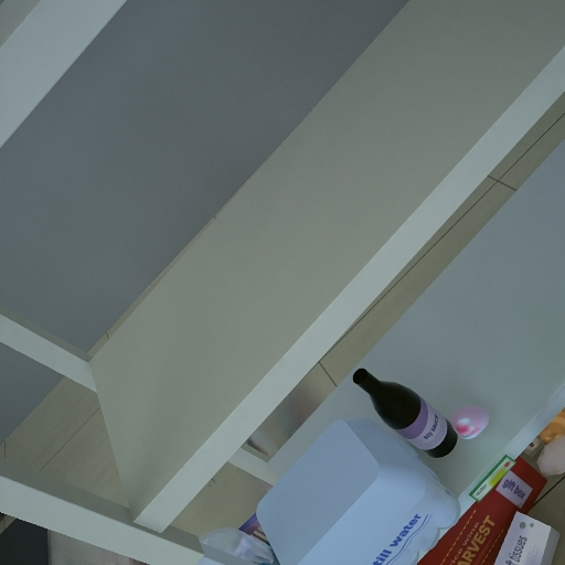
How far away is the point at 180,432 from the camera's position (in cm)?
82.9

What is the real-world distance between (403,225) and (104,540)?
21.29 inches

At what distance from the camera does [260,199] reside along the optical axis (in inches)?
40.41

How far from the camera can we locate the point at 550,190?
4.263ft

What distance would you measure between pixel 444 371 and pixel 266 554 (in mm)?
664

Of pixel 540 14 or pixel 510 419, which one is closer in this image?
pixel 540 14

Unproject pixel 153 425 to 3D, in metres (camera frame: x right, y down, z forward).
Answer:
(-0.182, 0.202, 0.876)

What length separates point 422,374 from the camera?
125.6 centimetres

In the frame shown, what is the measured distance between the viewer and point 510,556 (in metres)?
1.263

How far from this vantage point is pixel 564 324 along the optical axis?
1.114 meters

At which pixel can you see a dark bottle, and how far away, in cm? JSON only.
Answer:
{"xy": [426, 425], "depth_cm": 105.8}

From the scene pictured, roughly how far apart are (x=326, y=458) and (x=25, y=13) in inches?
30.03

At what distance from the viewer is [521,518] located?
129.0cm

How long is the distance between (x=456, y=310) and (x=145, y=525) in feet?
2.525

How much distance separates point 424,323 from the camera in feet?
4.343

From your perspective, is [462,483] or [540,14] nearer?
[540,14]

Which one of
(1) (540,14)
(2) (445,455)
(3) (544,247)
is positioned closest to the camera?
(1) (540,14)

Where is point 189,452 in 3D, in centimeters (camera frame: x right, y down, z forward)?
(-11.9, 21.8, 79.4)
